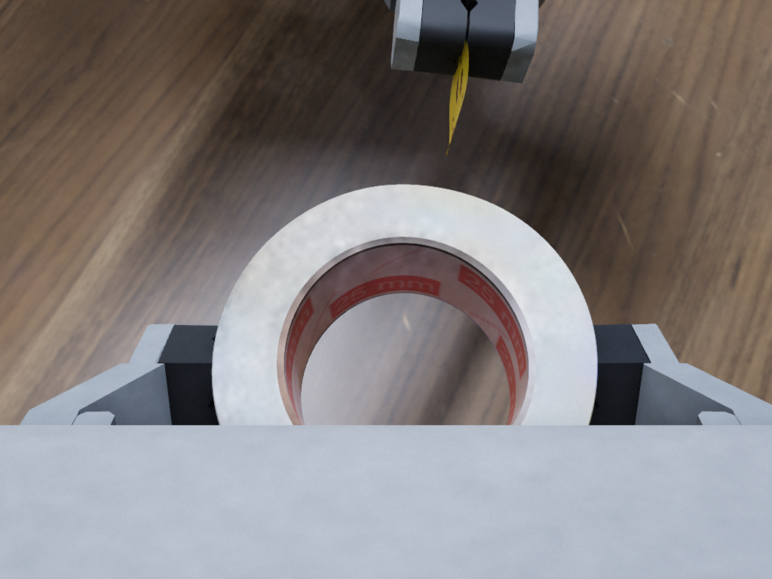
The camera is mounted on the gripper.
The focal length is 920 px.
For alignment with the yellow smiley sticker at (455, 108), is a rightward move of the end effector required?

yes

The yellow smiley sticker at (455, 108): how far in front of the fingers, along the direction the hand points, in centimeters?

3.9

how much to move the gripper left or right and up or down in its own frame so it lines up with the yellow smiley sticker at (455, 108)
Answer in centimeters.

1.2 to the right, 3.8 up

